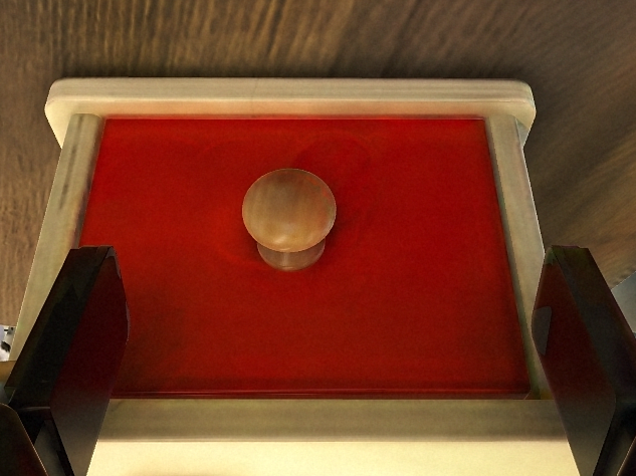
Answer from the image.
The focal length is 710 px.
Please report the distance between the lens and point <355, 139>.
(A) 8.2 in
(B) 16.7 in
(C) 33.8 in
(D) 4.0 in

(A)

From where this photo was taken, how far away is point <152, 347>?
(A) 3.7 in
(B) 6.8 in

(B)

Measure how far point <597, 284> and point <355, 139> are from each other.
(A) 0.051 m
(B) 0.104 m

(B)

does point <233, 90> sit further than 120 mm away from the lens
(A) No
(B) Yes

(B)

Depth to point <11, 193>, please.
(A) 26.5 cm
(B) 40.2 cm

(A)

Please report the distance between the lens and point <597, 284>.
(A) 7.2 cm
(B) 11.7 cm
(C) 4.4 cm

(B)

